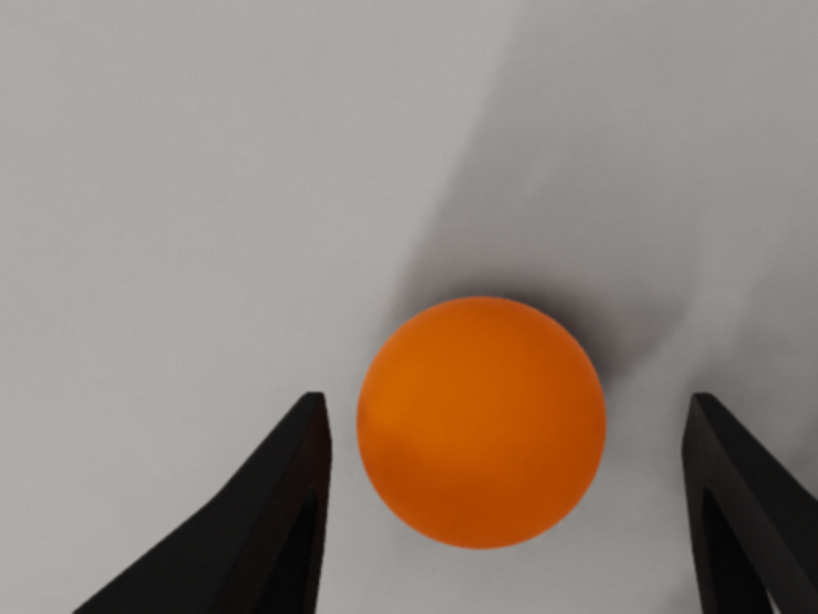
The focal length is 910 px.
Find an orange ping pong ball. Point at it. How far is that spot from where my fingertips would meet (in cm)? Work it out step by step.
Where the fingertips would meet: pixel (507, 418), depth ~ 14.9 cm
Orange ping pong ball: pixel (442, 413), depth ~ 12.9 cm
Forward = object depth - fingertip depth = 12.9 - 14.9 = -2.0 cm
Right of the fingertips ~ -1.0 cm
Down from the fingertips ~ -0.3 cm
Total distance = sqrt(forward**2 + right**2 + down**2) = sqrt((-2.0)**2 + (-1.0)**2 + (-0.3)**2) = 2.3 cm
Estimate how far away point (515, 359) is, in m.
0.132
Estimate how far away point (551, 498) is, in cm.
13.4
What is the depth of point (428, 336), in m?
0.136
